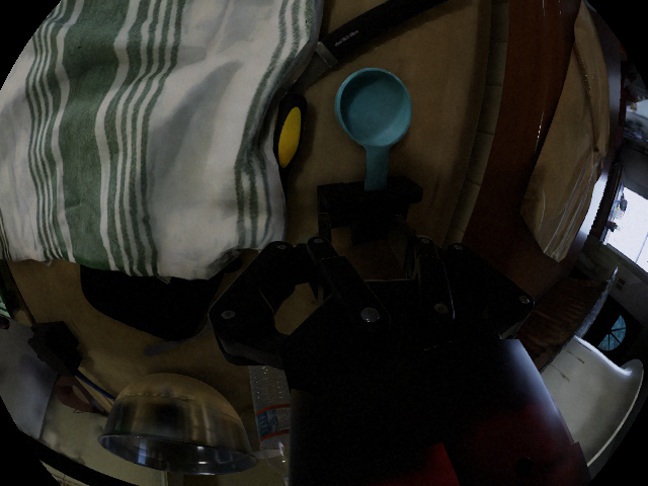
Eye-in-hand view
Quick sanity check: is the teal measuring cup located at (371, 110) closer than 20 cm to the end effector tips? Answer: Yep.
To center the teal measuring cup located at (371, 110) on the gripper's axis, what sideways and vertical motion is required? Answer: Right by 2.2 cm and up by 8.0 cm.
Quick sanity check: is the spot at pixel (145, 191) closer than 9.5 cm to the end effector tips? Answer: Nope.
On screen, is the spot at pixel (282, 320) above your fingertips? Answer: Nope.
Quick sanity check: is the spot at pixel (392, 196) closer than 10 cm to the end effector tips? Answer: Yep.
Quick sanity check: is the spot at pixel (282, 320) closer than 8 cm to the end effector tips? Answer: Nope.
